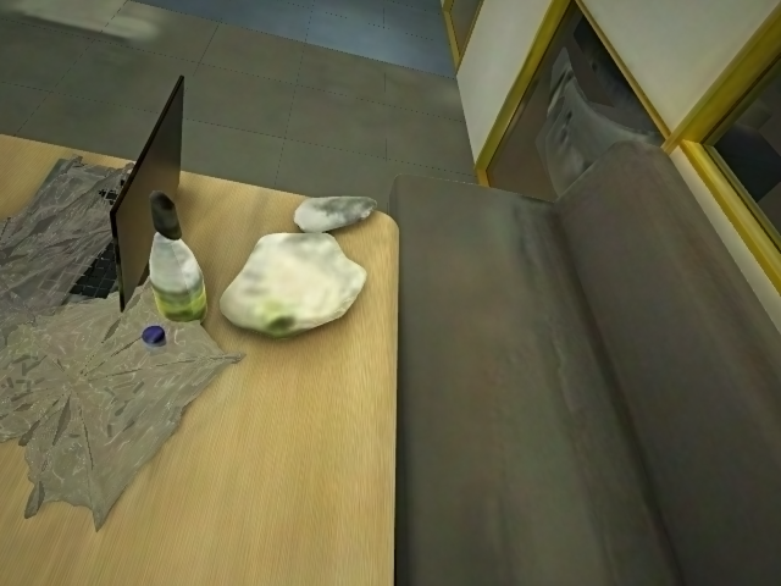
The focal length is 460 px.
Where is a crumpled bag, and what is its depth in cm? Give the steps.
Location: (328, 217)
Opposite edges: (334, 196), (336, 228)
Span in pixels = √((336 - 334)² + (228 - 196)²) = 32 px
Physical span ≈ 6.3 cm
Distance = focal length × physical span / span in pixels = 460 × 6.3 / 32 = 90.6 cm
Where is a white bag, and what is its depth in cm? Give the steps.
Location: (275, 278)
Opposite edges: (263, 334), (330, 235)
Span in pixels = √((330 - 263)² + (334 - 235)²) = 120 px
Physical span ≈ 19.3 cm
Distance = focal length × physical span / span in pixels = 460 × 19.3 / 120 = 74.0 cm
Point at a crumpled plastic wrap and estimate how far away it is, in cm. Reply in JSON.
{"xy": [77, 354], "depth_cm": 58.9}
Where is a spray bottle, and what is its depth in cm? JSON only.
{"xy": [169, 254], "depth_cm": 56.9}
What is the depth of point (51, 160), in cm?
79.4
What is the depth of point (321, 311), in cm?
70.4
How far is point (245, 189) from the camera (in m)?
0.866
